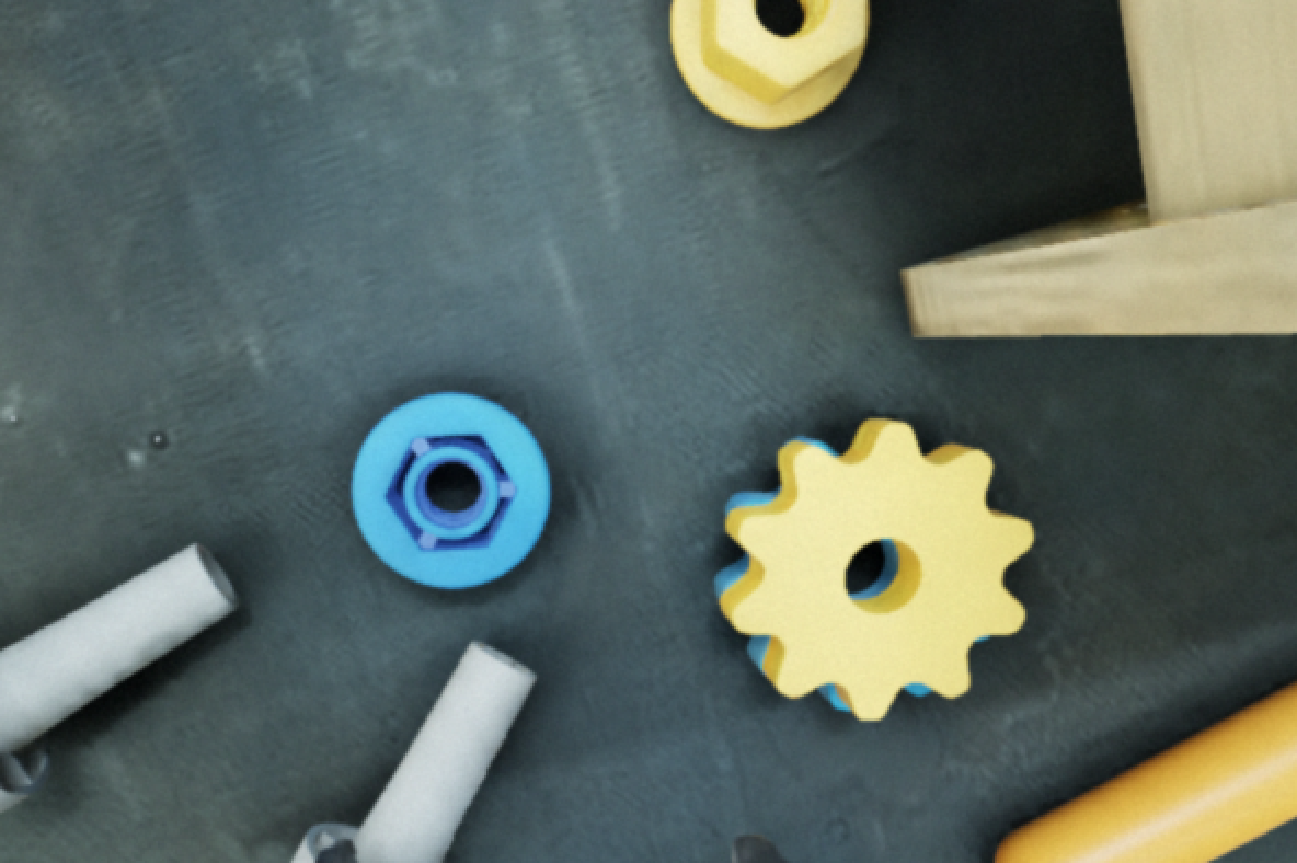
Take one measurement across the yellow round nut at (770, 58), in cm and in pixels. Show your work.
Actual size ≈ 3.2 cm
Endpoints: (674, 58), (861, 58)
Apparent size = 861 - 674 = 187 px
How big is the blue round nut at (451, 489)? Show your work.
Actual size ≈ 3.5 cm
Endpoints: (451, 392), (451, 589)
Apparent size = 589 - 392 = 197 px
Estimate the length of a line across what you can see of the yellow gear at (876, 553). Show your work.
Actual size ≈ 5.3 cm
Endpoints: (858, 716), (891, 420)
Apparent size = √((891 - 858)² + (716 - 420)²) = 298 px
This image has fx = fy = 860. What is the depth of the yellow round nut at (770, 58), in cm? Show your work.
Distance = focal length · actual size / apparent size = 860 · 3.2 / 187 = 14.7 cm
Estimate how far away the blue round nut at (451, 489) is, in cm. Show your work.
Distance = focal length · actual size / apparent size = 860 · 3.5 / 197 = 15.3 cm
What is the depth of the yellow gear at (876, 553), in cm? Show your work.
Distance = focal length · actual size / apparent size = 860 · 5.3 / 298 = 15.3 cm
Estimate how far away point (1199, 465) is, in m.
0.168
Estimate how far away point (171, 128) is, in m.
0.150
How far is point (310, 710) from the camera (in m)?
0.171
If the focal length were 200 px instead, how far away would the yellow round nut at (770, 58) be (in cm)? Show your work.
Distance = focal length · actual size / apparent size = 200 · 3.2 / 187 = 3.4 cm
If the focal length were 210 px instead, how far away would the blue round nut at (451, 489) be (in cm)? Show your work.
Distance = focal length · actual size / apparent size = 210 · 3.5 / 197 = 3.7 cm
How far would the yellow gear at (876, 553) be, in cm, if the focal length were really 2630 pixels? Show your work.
Distance = focal length · actual size / apparent size = 2630 · 5.3 / 298 = 46.8 cm
